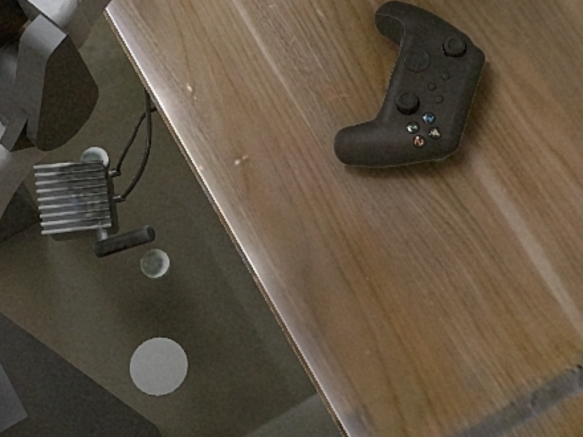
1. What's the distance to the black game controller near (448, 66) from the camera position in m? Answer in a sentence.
The camera is separated from the black game controller near (448, 66) by 1.32 metres.
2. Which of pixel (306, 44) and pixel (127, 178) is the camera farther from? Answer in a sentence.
Comparing pixel (127, 178) and pixel (306, 44), the more distant object is pixel (127, 178).
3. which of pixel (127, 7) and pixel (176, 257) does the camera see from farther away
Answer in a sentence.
Of pixel (127, 7) and pixel (176, 257), the more distant from the viewpoint is pixel (176, 257).
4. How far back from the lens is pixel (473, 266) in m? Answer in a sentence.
The range from the camera to pixel (473, 266) is 1.32 metres.
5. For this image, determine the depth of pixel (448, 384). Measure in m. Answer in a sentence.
Pixel (448, 384) appears at a camera distance of 1.29 metres.
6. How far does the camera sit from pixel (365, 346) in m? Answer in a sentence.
From the viewpoint of this photo, pixel (365, 346) is 1.31 metres away.
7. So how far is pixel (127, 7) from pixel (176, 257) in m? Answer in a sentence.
The actual distance between pixel (127, 7) and pixel (176, 257) is close to 0.88 metres.
